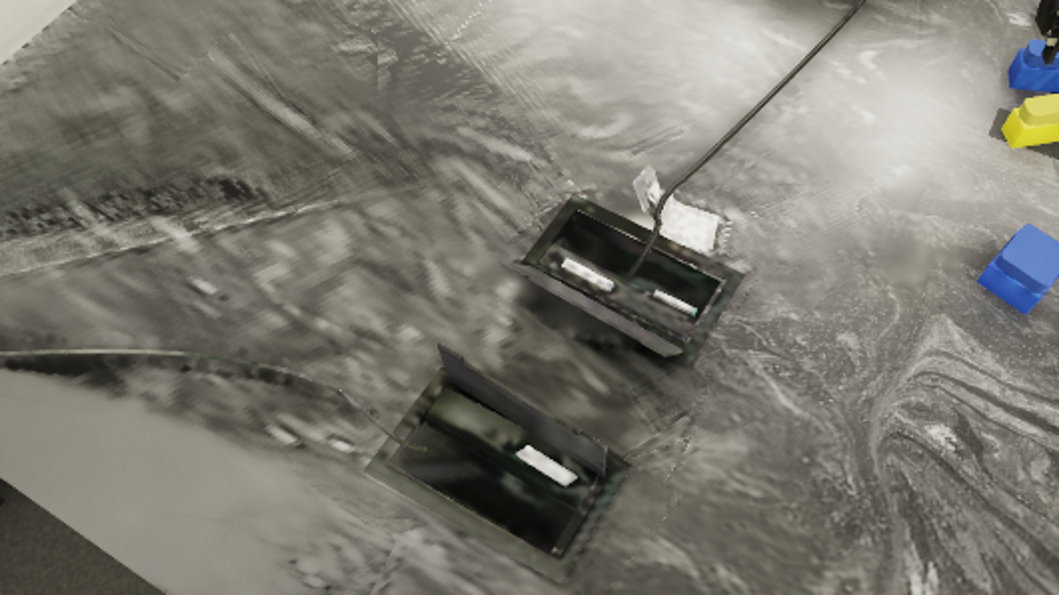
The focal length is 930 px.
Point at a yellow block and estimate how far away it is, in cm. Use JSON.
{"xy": [1034, 114], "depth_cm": 107.8}
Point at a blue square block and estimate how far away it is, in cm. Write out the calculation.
Pixel: (1042, 266)
Opposite edges: (1001, 299), (1050, 237)
Span in the image = √((1050 − 1001)² + (299 − 237)²) = 79 px
True span ≈ 8.2 cm
Distance from the camera = focal length × true span / span in the image = 930 × 8.2 / 79 = 96.5 cm
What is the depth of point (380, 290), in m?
1.03
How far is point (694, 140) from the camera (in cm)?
112.8
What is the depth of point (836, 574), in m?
0.89
